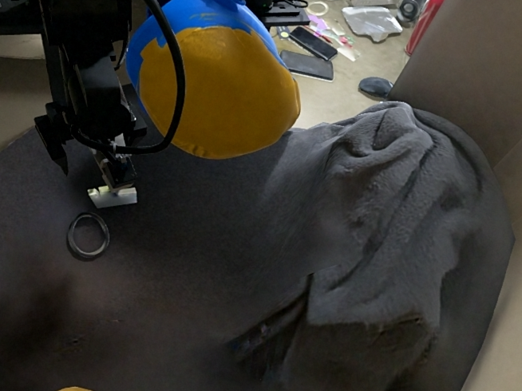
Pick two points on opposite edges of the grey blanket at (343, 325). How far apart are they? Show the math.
True size ≈ 29.1 cm
Opposite edges: (268, 304), (474, 362)
Apparent size = √((474 - 268)² + (362 - 304)²) = 214 px
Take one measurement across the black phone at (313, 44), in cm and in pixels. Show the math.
True size ≈ 15.7 cm
Opposite edges: (292, 30), (332, 57)
Apparent size = √((332 - 292)² + (57 - 30)²) = 48 px
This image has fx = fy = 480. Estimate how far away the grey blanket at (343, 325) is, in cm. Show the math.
Depth = focal length × true size / apparent size = 480 × 29.1 / 214 = 65.3 cm
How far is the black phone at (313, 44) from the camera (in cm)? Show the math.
Depth = focal length × true size / apparent size = 480 × 15.7 / 48 = 157.0 cm
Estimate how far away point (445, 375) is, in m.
0.625
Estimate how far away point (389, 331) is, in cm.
62.0
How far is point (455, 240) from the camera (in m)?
0.658
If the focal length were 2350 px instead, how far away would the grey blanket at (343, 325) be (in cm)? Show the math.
Depth = focal length × true size / apparent size = 2350 × 29.1 / 214 = 319.6 cm
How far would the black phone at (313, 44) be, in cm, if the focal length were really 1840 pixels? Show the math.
Depth = focal length × true size / apparent size = 1840 × 15.7 / 48 = 601.8 cm
